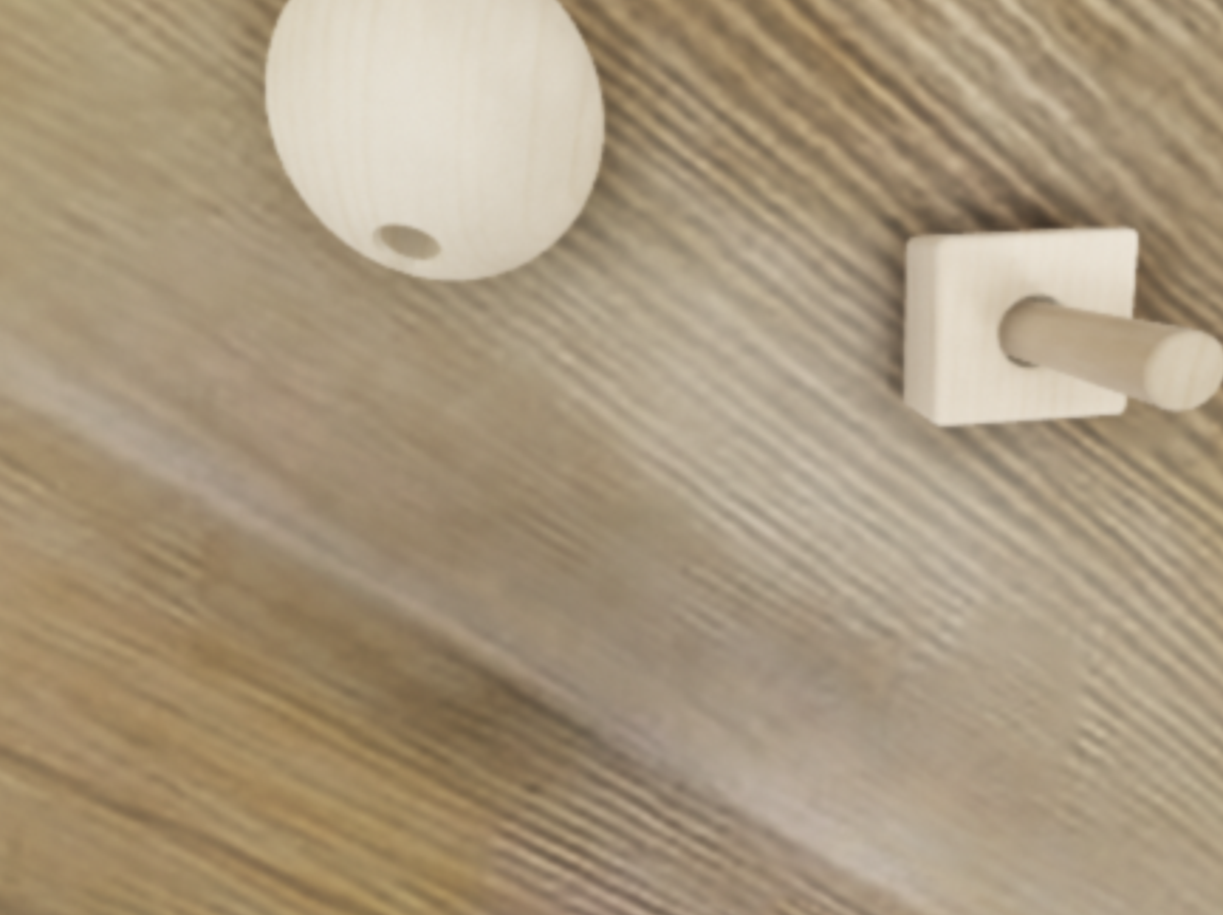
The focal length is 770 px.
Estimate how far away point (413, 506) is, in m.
0.135
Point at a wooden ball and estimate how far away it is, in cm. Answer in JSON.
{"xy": [374, 74], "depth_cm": 8.0}
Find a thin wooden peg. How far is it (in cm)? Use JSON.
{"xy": [1153, 377], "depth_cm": 8.2}
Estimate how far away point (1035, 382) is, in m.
0.117
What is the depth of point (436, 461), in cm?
13.3
